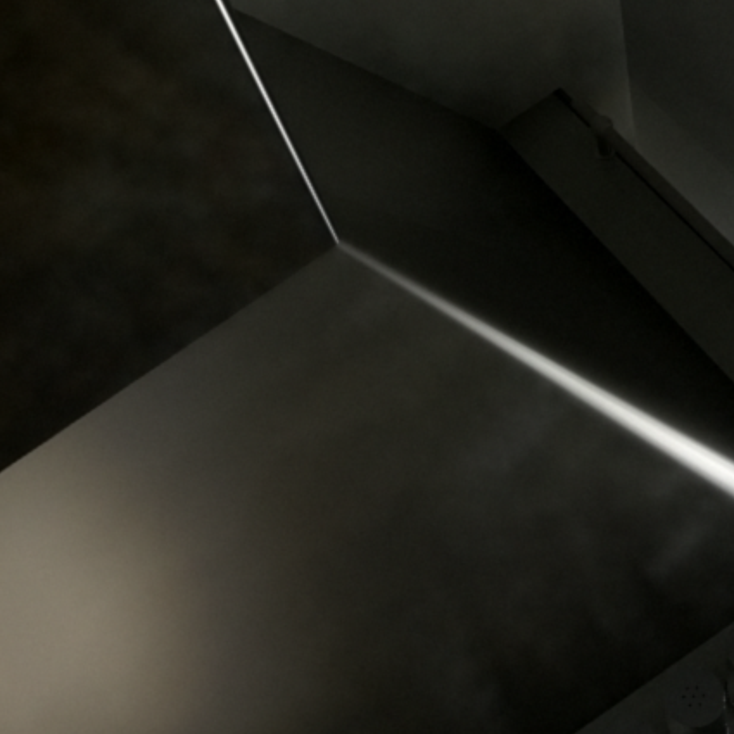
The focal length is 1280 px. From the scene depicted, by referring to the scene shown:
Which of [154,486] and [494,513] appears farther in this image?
[494,513]

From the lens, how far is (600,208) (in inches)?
36.23

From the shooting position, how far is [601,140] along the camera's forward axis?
92.3cm

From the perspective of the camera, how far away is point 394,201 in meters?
0.669

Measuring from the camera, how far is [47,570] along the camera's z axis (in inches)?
23.27

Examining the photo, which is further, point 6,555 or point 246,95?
point 6,555

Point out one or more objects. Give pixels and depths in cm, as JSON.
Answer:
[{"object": "shaker", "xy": [707, 721], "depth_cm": 65.9}]

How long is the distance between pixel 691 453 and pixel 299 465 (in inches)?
8.88

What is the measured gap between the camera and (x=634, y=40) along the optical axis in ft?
3.150

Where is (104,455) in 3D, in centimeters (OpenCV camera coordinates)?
(-11.9, 4.0, 57.8)

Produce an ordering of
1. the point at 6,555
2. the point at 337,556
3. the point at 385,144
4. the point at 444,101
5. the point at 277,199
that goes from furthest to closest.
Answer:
the point at 444,101 → the point at 385,144 → the point at 337,556 → the point at 6,555 → the point at 277,199

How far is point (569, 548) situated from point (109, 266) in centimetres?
31.2

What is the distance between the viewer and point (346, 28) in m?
0.825

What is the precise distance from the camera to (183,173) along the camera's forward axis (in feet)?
1.632

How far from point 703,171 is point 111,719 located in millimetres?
616

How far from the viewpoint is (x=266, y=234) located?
1.795 ft

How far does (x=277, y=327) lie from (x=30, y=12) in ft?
0.677

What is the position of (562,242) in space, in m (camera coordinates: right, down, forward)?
(0.126, -0.080, 0.831)
